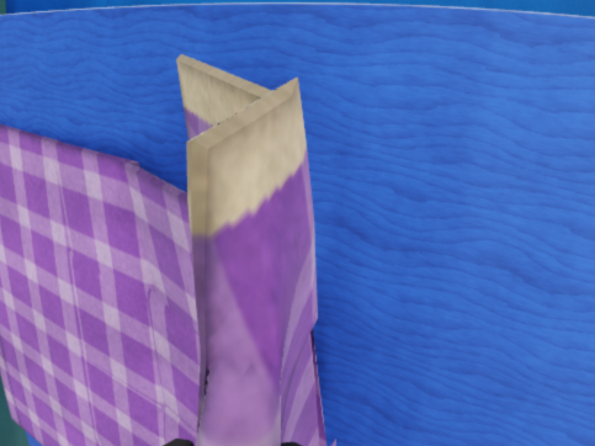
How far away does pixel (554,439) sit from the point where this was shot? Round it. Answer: 0.21 m
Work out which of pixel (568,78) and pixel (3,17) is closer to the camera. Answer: pixel (568,78)
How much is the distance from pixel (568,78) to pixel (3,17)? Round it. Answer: 0.32 m
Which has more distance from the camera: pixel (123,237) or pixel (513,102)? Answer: pixel (123,237)
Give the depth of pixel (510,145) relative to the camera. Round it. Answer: 0.19 m
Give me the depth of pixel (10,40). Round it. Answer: 0.32 m
